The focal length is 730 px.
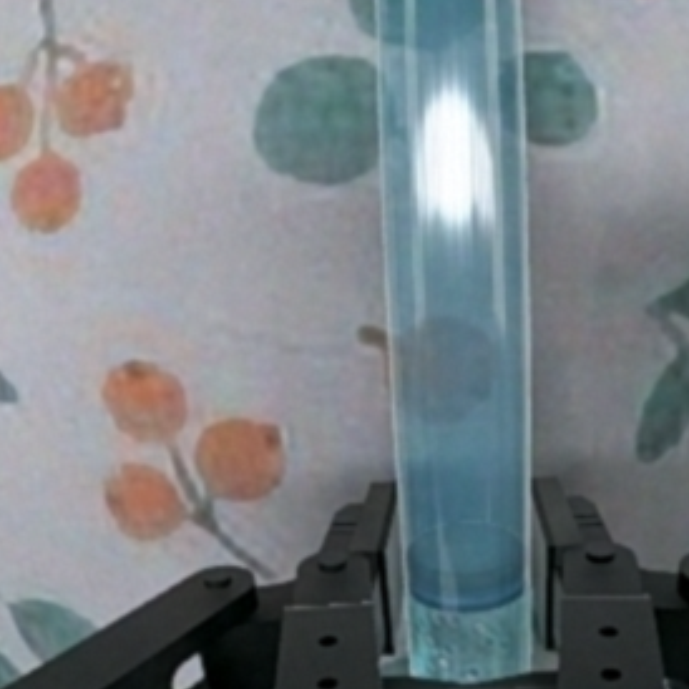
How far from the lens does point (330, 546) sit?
13.4 centimetres

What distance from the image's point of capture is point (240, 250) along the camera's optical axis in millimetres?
165

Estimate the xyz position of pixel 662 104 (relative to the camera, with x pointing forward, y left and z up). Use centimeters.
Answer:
(14.5, -6.9, 5.4)

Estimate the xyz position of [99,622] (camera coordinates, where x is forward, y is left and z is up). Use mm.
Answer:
(192, 73, -78)

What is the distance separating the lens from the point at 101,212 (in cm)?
16.9

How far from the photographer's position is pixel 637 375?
0.157 metres

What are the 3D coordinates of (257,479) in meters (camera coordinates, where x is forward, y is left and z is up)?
(0.175, 0.022, -0.032)

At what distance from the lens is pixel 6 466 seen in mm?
186

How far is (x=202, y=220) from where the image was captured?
0.165 meters

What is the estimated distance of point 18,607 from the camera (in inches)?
7.70

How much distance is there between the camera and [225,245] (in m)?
0.166

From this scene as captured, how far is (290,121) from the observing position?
0.519 feet
